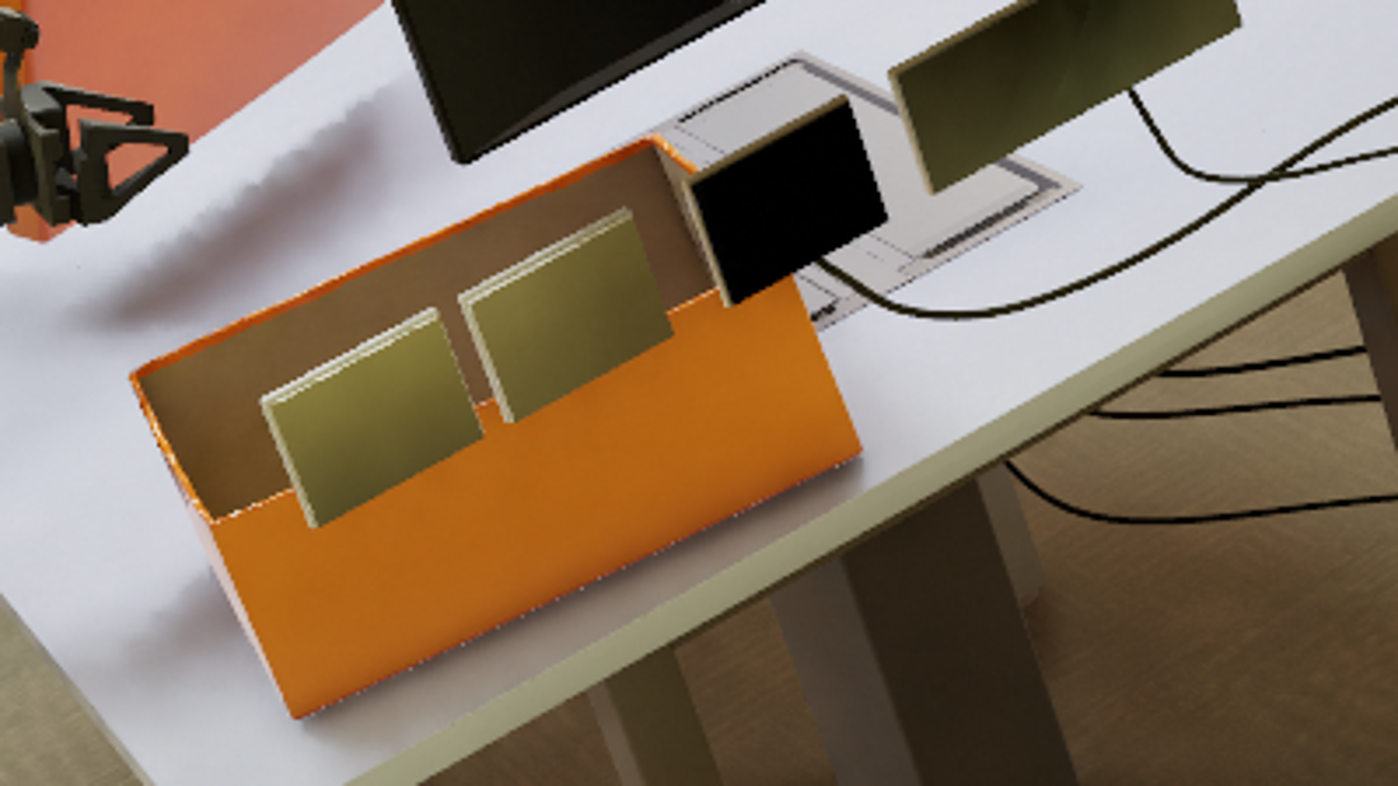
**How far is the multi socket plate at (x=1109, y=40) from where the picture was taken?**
7.7ft from the camera.

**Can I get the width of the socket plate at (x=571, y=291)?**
About 0.4ft.

